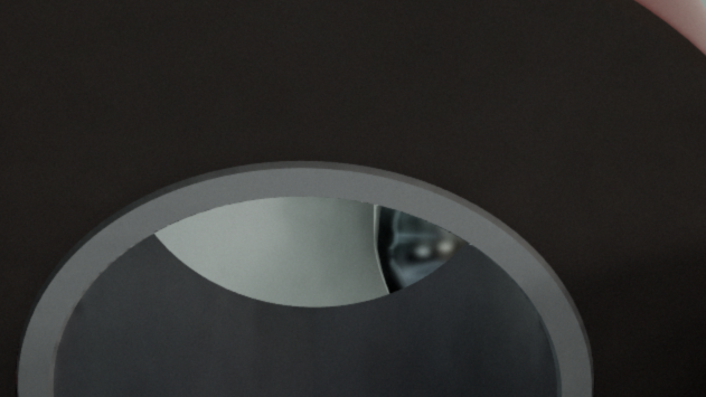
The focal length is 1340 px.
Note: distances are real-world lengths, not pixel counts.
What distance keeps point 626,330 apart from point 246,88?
0.02 m

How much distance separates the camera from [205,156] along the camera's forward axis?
60mm

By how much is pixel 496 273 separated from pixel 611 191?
0.03m

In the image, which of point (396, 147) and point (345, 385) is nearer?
point (396, 147)

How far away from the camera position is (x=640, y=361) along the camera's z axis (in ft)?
0.22

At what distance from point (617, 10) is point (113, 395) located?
3.8 centimetres

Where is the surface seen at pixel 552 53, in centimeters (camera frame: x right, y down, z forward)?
(0.9, -0.6, 5.7)

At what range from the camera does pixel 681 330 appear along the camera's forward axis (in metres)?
0.07

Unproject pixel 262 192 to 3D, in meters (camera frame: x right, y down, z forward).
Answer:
(-0.004, 0.000, 0.061)

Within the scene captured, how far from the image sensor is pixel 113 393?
78mm

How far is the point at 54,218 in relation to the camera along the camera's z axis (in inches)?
2.43

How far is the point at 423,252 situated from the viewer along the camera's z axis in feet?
0.74

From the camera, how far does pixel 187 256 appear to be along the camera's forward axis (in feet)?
0.83

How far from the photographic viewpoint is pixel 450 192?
6.1 centimetres

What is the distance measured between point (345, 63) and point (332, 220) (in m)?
0.19

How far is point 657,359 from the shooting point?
2.62 inches

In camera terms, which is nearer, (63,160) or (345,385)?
(63,160)

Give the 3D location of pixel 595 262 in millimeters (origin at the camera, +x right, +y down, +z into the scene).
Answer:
(11, 3, 63)

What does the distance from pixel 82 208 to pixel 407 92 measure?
1.6 centimetres
